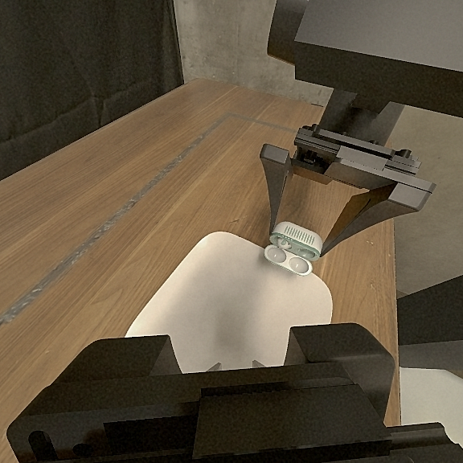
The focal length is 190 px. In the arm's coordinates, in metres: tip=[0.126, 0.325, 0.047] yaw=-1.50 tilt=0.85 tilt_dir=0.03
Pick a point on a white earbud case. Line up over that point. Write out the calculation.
White earbud case: at (305, 247)
Spot straight below the gripper: (234, 364)
Offset right in the picture ≈ 0.081 m
Offset up in the picture ≈ 0.102 m
Picture right, in the arm's axes = (cos(yaw), sin(yaw)) = (cos(-1.50), sin(-1.50)) = (0.071, -0.997)
Picture up, in the arm's axes = (-sin(yaw), cos(yaw)) = (0.997, 0.071)
Move = offset right × picture right + offset up × picture up = 0.081 × (0.071, -0.997) + 0.102 × (0.997, 0.071) = (0.107, -0.074) m
Target = tip + move = (0.126, 0.325) + (0.107, -0.074) = (0.233, 0.251) m
Length of the move = √(0.107² + (-0.074)²) = 0.130 m
Lined up before the move (within 0.02 m)? 0.130 ≥ 0.02, so no
